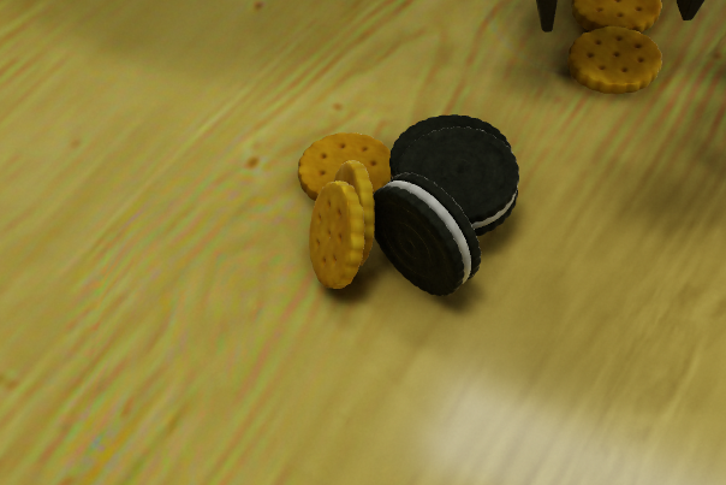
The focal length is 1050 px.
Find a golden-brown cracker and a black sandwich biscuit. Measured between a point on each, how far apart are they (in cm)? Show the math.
Golden-brown cracker: pixel (612, 74), depth ~ 38.8 cm
Black sandwich biscuit: pixel (408, 219), depth ~ 31.9 cm
Gap across the image ~ 10.1 cm
Depth gap = 38.8 - 31.9 = 6.9 cm
Straight-line distance = sqrt(gap across the image**2 + depth gap**2) = sqrt(10.1**2 + 6.9**2) = 12.2 cm
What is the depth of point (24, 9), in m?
0.456
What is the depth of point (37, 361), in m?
0.340
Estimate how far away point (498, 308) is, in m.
0.335
